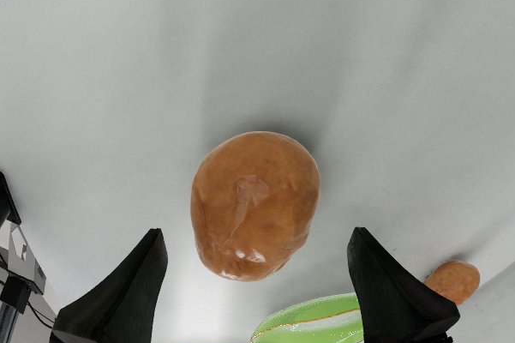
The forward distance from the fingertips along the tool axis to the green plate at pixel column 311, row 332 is 83 millimeters.
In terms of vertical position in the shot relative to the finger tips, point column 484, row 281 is further down.
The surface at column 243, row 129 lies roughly 61 millimeters from the fingertips.
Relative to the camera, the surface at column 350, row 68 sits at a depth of 104 millimeters.
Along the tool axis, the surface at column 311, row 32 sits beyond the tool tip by 29 millimeters.
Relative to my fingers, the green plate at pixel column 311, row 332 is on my right.
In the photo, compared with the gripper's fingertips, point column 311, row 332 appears lower.
